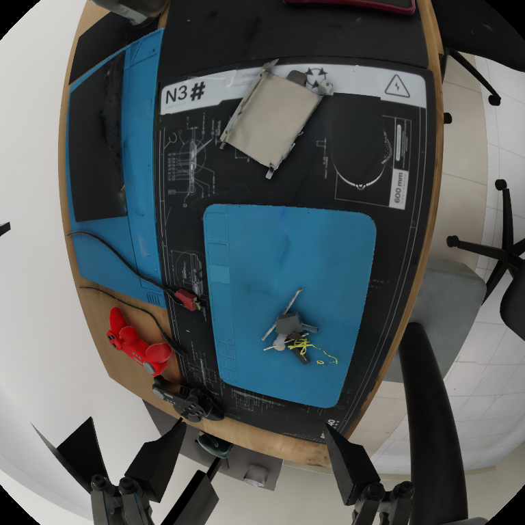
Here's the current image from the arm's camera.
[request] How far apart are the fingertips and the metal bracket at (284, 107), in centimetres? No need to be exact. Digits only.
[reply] 28
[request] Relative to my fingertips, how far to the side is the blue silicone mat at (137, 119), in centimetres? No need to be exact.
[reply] left 18
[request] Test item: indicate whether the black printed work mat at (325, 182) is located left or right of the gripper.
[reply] right
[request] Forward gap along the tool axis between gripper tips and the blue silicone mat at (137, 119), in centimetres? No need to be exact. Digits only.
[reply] 15
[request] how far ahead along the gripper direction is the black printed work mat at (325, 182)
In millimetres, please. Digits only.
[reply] 98
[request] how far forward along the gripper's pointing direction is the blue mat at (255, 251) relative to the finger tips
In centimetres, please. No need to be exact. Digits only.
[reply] 15
